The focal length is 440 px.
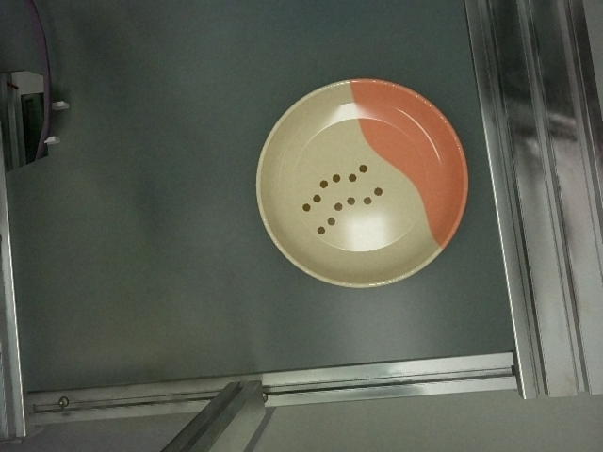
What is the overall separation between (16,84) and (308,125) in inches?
12.42

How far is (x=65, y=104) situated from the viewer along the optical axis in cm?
40.9

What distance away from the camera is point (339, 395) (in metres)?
0.37

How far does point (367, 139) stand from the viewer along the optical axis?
35.6cm

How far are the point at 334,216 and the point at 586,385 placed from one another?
0.24 meters

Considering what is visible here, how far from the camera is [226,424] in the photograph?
0.28m

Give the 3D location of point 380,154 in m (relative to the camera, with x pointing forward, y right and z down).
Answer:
(0.354, 0.063, -0.057)

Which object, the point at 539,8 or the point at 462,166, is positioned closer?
the point at 462,166

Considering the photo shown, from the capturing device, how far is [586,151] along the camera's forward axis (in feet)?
1.18

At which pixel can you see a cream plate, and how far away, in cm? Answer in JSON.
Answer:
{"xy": [373, 204], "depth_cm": 35.3}

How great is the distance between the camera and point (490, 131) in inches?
14.29

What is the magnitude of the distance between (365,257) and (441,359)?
10.5 centimetres

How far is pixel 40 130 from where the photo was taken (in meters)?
0.46

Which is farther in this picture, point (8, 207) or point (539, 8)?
point (8, 207)

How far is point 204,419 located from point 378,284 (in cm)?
15.3

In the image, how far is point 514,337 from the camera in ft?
1.16

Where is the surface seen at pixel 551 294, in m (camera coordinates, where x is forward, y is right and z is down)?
(0.351, 0.197, 0.054)

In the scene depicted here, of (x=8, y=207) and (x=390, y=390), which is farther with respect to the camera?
(x=8, y=207)
